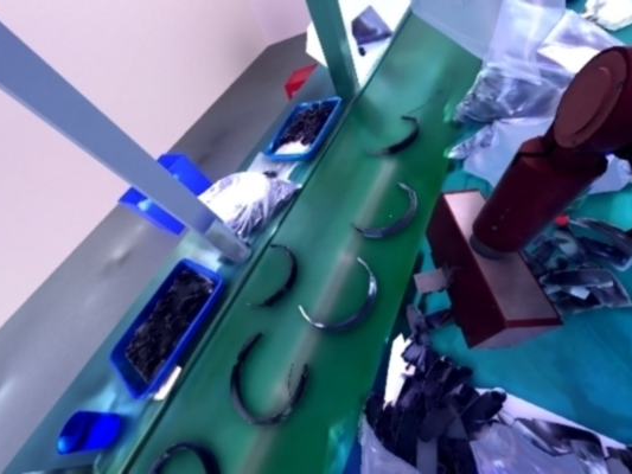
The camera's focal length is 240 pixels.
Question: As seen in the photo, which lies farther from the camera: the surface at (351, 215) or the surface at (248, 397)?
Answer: the surface at (351, 215)

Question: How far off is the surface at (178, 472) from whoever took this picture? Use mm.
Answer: 467mm

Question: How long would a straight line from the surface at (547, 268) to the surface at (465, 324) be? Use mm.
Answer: 268mm

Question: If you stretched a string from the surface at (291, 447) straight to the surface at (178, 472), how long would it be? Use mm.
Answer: 251mm

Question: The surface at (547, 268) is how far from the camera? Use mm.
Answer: 415mm

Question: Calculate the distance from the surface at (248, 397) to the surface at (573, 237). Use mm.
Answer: 665mm

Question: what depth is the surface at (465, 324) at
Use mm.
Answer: 270mm

